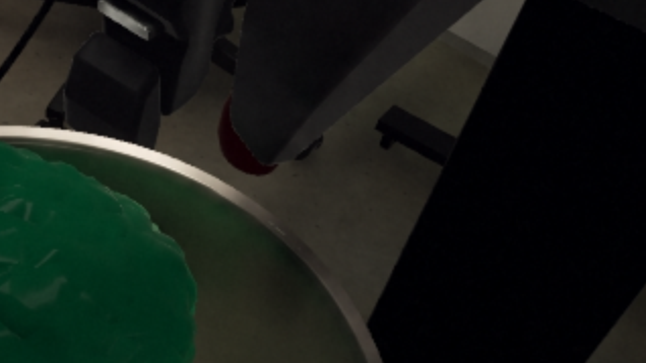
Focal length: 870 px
I need to know: is the green toy broccoli at (45, 349) nearer the camera than the spot at pixel (571, 118) is? Return a boolean.
true
I need the actual distance from the green toy broccoli at (45, 349) to the spot at pixel (232, 329), not the on-screen one. Tell me briefly.
Just about 52 millimeters.
Could you check if the spot at pixel (399, 246) is closer to the camera than 2000 millimeters? Return a boolean.
true
what is distance between the spot at pixel (571, 118) and the spot at pixel (399, 246)
Tell me briefly.
Roughly 1091 millimeters.
The spot at pixel (525, 61) nearer to the lens than the spot at pixel (232, 329)? Return a boolean.
false
